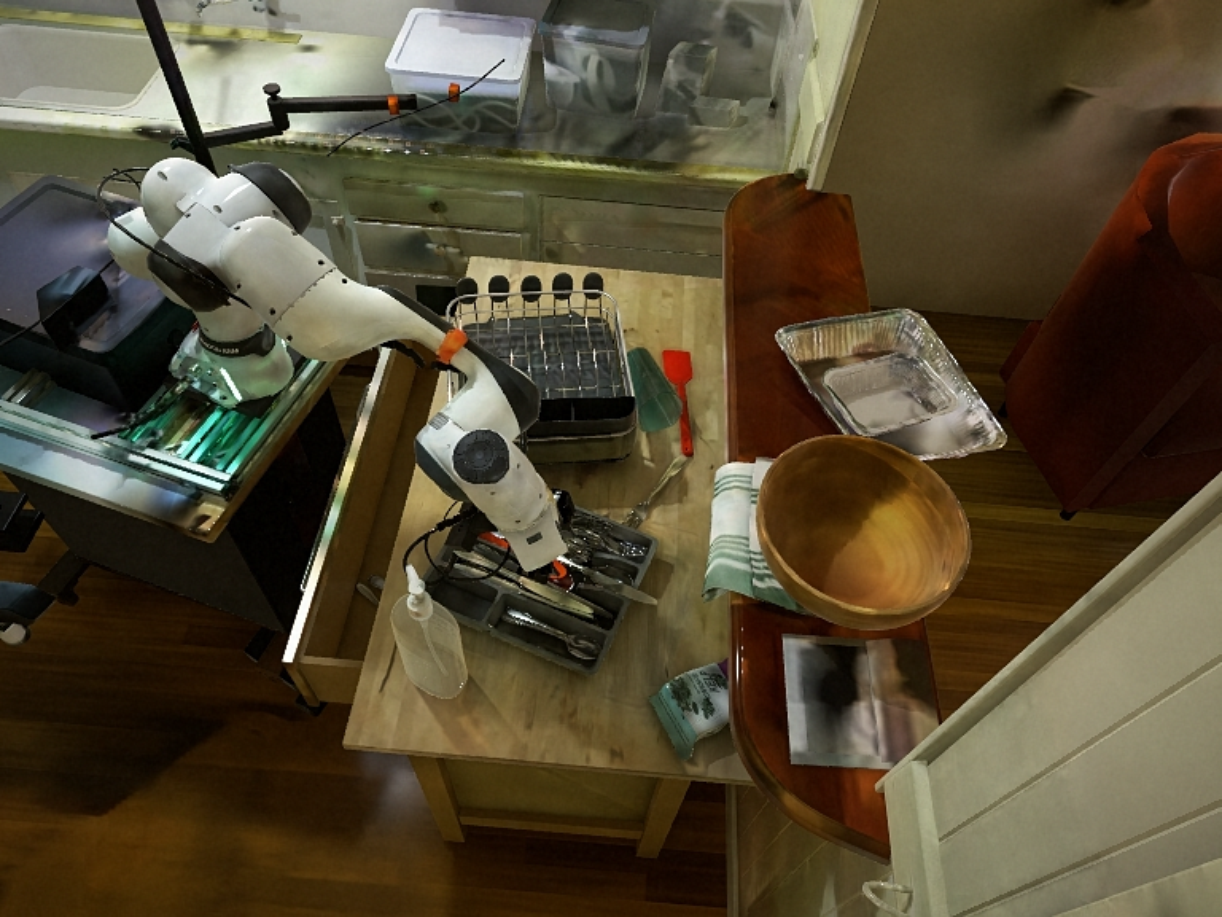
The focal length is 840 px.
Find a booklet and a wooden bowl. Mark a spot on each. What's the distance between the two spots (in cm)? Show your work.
Booklet: at (885, 680), depth ≈ 110.3 cm
Wooden bowl: at (856, 526), depth ≈ 122.7 cm
Difference in the image plane ≈ 19.3 cm
Depth difference = 122.7 − 110.3 = 12.4 cm
Straight-line distance = √(difference in the image plane² + depth difference²) = √(19.3² + 12.4²) = 22.9 cm
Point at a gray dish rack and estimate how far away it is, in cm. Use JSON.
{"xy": [557, 343], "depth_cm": 160.8}
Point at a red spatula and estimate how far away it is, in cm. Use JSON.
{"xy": [677, 373], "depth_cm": 163.8}
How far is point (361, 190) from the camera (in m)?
2.176
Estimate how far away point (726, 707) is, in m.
1.199
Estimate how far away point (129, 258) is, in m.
1.278
